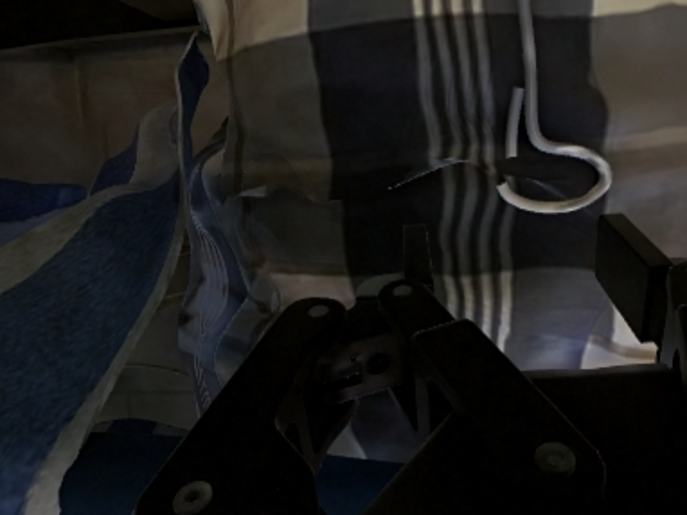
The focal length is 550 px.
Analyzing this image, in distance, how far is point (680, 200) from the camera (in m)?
0.283

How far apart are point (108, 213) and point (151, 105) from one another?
777 mm

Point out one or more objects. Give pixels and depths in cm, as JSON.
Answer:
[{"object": "hanger", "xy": [531, 58], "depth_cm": 27.5}]

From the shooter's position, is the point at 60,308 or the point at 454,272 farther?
the point at 454,272

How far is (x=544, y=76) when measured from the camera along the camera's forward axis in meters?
0.281

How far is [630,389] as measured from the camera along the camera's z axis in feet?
0.287

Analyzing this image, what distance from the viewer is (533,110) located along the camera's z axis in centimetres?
27.9

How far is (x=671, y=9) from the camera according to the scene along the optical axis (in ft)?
0.896

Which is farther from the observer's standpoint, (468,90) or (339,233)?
(339,233)

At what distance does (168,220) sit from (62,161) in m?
0.854

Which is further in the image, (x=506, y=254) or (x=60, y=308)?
(x=506, y=254)

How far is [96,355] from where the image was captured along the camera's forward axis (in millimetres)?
252

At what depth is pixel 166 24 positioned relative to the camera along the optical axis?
869 millimetres

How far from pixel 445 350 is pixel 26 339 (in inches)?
8.43

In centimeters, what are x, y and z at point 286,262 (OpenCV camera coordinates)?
(-3.4, 0.2, 36.3)

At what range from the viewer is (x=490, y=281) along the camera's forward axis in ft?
1.047

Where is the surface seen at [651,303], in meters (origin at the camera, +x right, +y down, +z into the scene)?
(0.075, 0.011, 0.125)

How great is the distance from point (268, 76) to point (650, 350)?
29.4 cm
